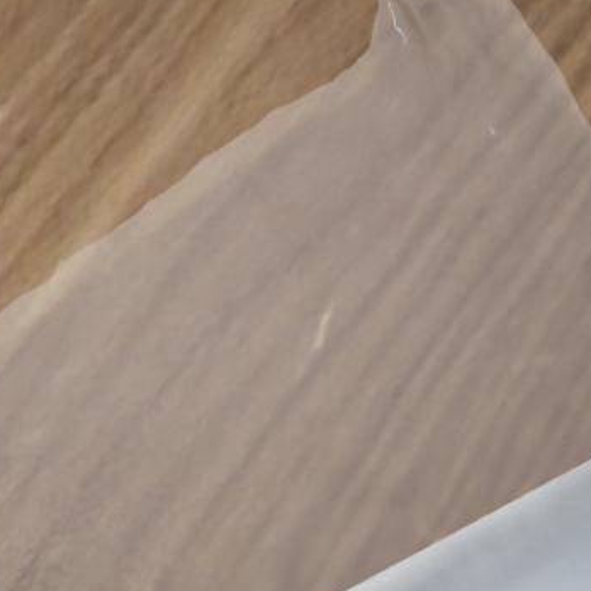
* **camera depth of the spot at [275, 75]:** 0.407m.
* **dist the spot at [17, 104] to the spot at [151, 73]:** 0.025m.
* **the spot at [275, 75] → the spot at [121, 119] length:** 0.030m.
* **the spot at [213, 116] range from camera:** 0.400m.
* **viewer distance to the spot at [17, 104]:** 0.404m.
